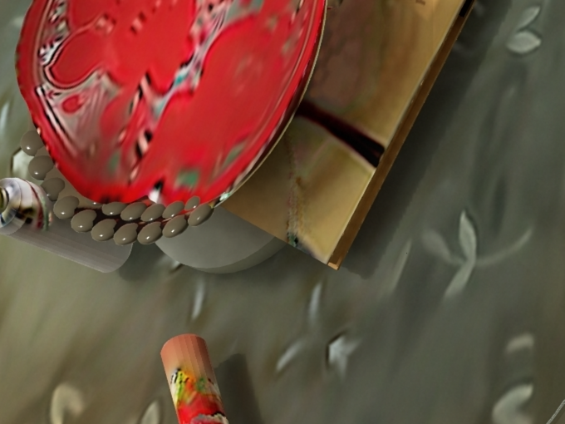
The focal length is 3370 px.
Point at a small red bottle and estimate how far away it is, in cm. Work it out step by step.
Location: (179, 357)
Edge pixels: (172, 399), (218, 386)
Size in pixels = √((218 - 172)² + (399 - 386)²) = 48 px
Real size ≈ 3.7 cm
Distance = focal length × real size / size in pixels = 3370 × 3.7 / 48 = 259.8 cm
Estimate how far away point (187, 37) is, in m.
2.67
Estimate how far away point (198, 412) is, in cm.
263.8
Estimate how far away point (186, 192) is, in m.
2.64
